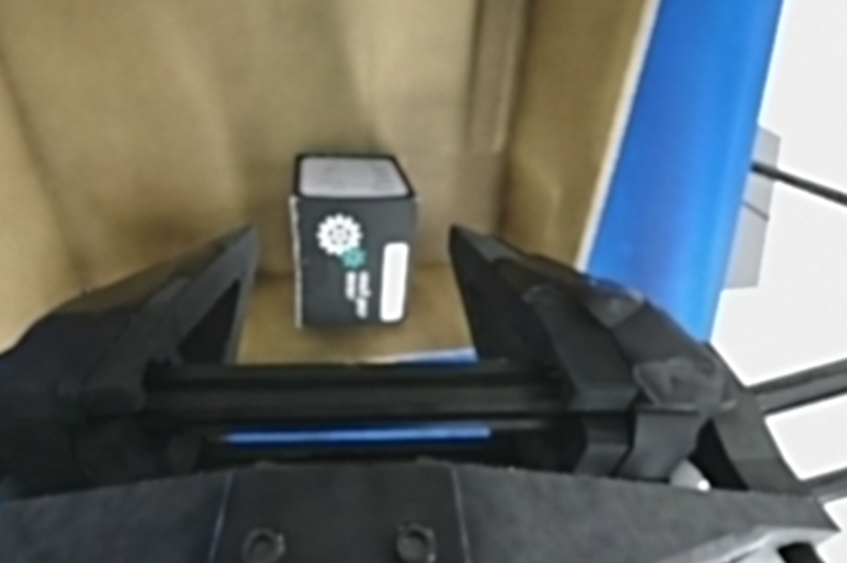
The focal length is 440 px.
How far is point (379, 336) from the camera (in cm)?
18.9
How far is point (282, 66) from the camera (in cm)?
18.5
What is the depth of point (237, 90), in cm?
18.7
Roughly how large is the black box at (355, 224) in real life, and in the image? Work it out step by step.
Actual size ≈ 7.8 cm
Edges: (355, 153), (355, 327)
Size in the image = 327 - 153 = 174 px
